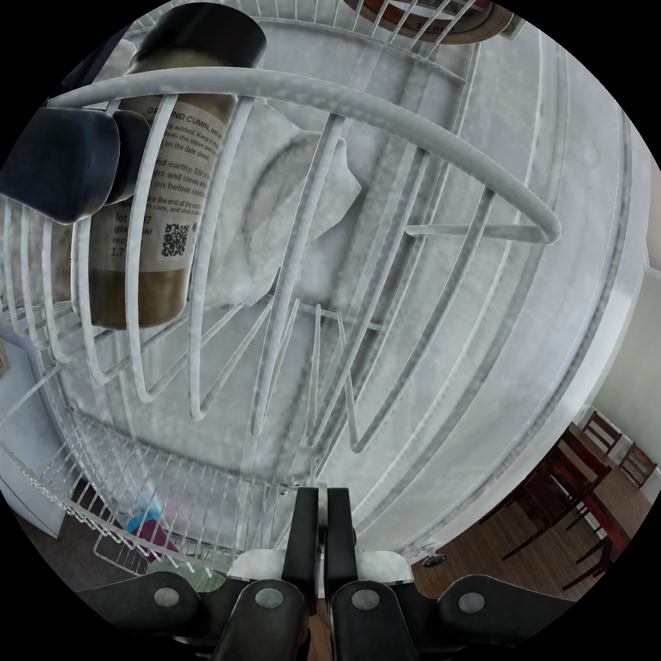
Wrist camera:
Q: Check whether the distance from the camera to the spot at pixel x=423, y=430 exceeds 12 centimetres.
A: Yes
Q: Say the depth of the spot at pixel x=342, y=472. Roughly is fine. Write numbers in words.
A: Twenty-three centimetres
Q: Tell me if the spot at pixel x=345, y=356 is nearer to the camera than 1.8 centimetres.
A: No
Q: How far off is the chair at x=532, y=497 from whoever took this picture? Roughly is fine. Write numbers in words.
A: Ninety-eight centimetres
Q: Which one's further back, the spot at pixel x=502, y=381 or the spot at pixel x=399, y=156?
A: The spot at pixel x=502, y=381
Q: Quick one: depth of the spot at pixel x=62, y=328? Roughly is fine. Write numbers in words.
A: Fourteen centimetres
